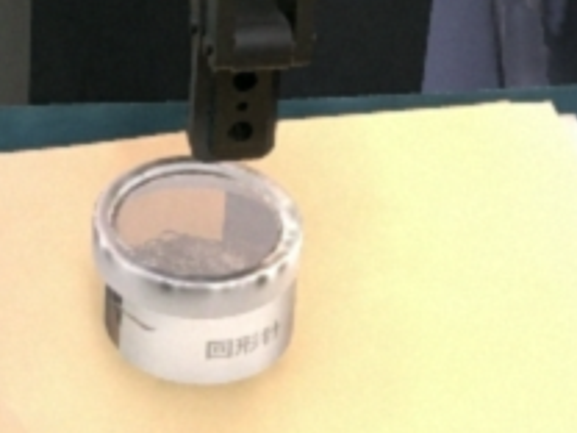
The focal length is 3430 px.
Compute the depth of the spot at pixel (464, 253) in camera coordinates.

102 cm

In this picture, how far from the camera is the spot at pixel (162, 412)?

96 cm

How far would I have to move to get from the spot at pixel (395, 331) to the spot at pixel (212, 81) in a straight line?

15 cm

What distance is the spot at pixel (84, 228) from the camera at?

102 cm

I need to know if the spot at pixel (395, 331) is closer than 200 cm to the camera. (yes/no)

yes

